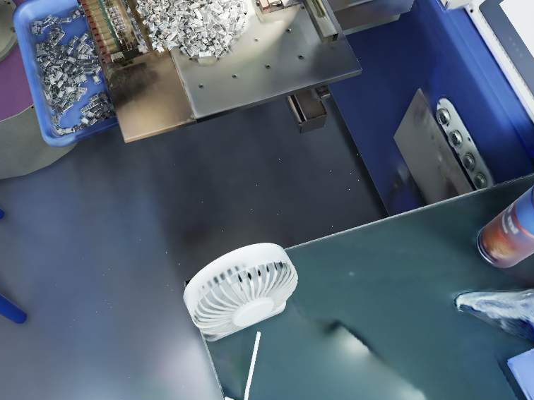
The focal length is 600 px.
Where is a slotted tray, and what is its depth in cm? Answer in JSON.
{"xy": [111, 37], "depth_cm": 85.0}
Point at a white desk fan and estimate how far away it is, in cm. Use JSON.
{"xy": [262, 275], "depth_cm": 69.8}
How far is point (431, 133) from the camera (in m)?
1.127
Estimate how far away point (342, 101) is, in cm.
152.8
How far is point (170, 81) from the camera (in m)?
0.839
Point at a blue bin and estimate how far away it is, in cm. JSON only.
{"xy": [34, 70], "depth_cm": 91.3}
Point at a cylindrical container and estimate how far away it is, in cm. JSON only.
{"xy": [507, 241], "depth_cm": 73.4}
